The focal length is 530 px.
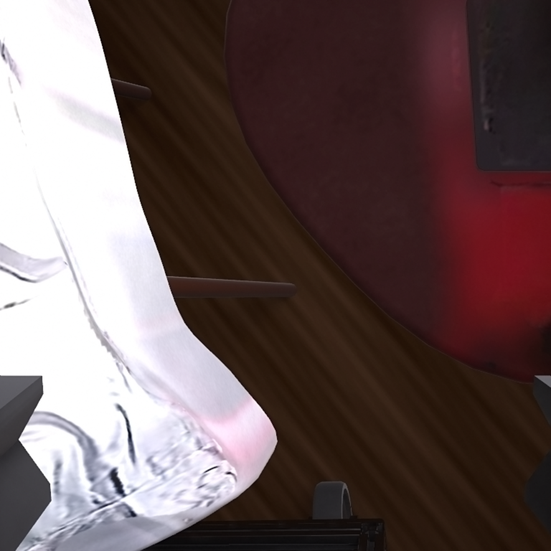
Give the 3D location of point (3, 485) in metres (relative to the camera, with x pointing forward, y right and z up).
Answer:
(0.076, -0.039, -0.030)

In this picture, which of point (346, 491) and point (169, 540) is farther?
point (346, 491)

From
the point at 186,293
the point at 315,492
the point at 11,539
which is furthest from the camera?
the point at 315,492

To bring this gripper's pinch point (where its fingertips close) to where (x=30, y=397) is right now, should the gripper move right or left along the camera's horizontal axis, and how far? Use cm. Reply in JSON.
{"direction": "left", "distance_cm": 3.8}

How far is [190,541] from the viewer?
27.51 inches

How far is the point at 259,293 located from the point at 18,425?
707 mm

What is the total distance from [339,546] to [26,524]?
0.67 metres

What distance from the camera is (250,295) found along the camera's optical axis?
2.504ft

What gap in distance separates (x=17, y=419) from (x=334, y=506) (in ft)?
2.65

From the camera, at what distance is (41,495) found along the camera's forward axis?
0.08m

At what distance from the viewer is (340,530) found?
2.183ft

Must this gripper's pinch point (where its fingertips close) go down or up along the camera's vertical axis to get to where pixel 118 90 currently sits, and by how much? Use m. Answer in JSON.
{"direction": "up", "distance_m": 0.323}

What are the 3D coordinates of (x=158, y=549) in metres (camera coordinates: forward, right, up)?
(0.717, -0.158, -0.372)

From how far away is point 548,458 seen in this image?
0.273 ft

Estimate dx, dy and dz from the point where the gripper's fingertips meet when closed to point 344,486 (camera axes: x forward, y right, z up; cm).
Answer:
(75.8, 10.9, -31.8)

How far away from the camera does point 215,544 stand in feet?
2.27

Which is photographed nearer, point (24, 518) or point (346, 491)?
point (24, 518)

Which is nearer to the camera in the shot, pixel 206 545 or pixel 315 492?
pixel 206 545

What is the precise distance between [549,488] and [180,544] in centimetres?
72.2

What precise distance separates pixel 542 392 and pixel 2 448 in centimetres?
8.0

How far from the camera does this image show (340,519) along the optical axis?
2.273 feet

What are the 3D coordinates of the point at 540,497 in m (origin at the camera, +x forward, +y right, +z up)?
(0.081, 0.040, -0.034)

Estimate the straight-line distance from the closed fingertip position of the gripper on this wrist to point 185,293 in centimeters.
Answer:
51.2

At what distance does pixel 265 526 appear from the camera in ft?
2.30

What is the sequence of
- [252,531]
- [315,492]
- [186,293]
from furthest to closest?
[315,492]
[252,531]
[186,293]

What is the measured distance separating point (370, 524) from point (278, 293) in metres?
0.36

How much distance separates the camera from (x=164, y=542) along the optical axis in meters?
0.71
